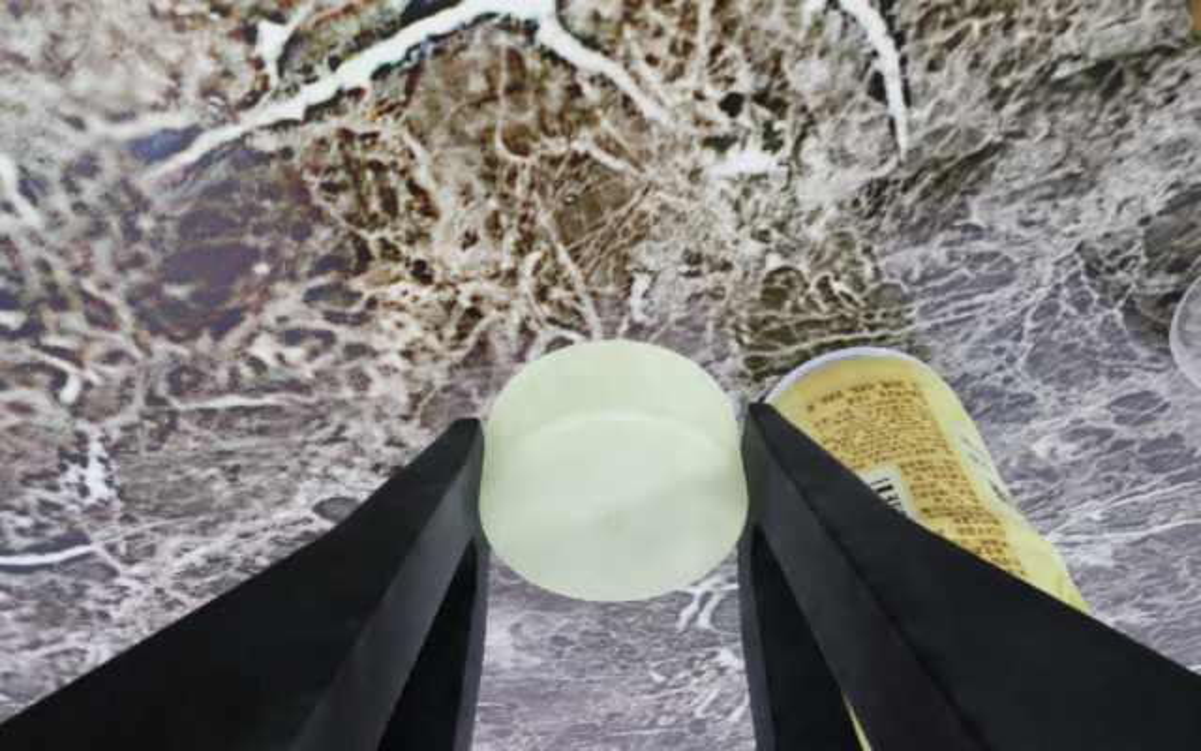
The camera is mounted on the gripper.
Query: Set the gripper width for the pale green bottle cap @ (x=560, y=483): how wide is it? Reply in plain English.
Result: Around 2.7 centimeters, I'd say.
